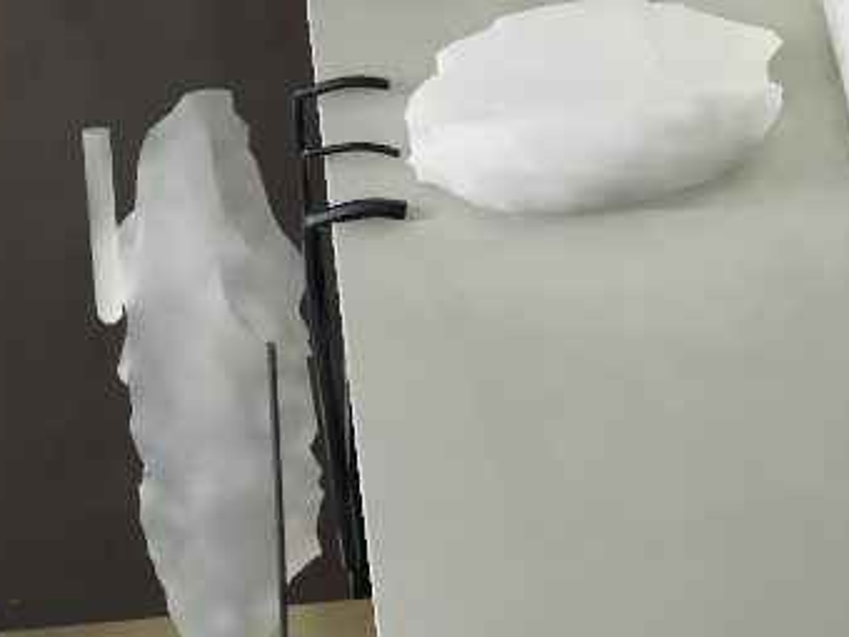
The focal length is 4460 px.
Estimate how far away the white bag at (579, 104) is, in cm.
176.7
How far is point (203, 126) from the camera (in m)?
1.997
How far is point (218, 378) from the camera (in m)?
1.998
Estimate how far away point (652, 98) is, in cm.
174.0
